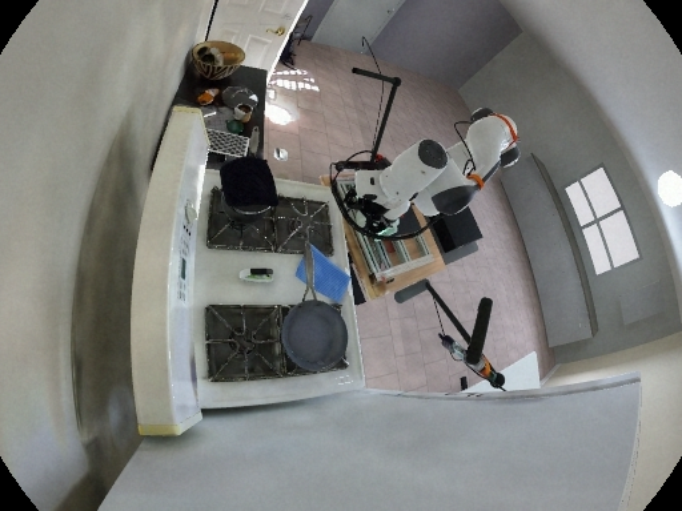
Looking at this photo, is the surface at <60, 302> or the grey frying pan seen at <316, 329> farther from where the picture was taken?
[A] the grey frying pan seen at <316, 329>
[B] the surface at <60, 302>
Answer: A
In this photo, does the patterned bowl seen at <216, 71> lie less than 200 cm from the point the shot was taken from?
[A] No
[B] Yes
Answer: B
Depth to the black saucepan seen at <227, 208>, please.
[A] 35 cm
[B] 73 cm
[C] 327 cm
[D] 155 cm
Answer: B
What's the camera's distance to the black cloth mitt seen at <255, 178>?
[A] 72 cm
[B] 28 cm
[C] 117 cm
[D] 45 cm
Answer: A
Check whether the surface at <200, 141> lies at a greater depth than the surface at <156, 229>.
[A] Yes
[B] No
Answer: A
Estimate depth: the surface at <59, 190>.
[A] 17 cm
[B] 7 cm
[C] 11 cm
[D] 27 cm
Answer: D
Which is farther away in this picture, the surface at <273, 133> or the surface at <164, 495>?
[A] the surface at <273, 133>
[B] the surface at <164, 495>
Answer: A
